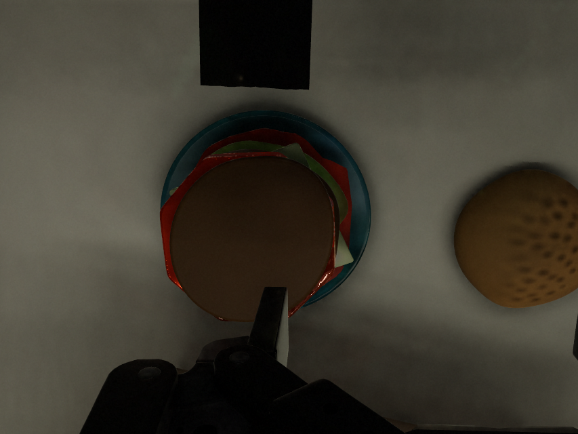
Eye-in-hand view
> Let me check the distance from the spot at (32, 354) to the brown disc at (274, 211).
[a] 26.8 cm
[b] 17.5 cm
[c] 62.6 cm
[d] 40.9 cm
[b] 17.5 cm
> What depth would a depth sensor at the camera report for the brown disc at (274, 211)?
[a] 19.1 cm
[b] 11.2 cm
[a] 19.1 cm
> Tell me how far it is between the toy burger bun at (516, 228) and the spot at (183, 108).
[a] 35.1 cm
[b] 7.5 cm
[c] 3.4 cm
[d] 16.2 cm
[d] 16.2 cm
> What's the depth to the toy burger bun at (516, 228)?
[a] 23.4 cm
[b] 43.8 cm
[a] 23.4 cm
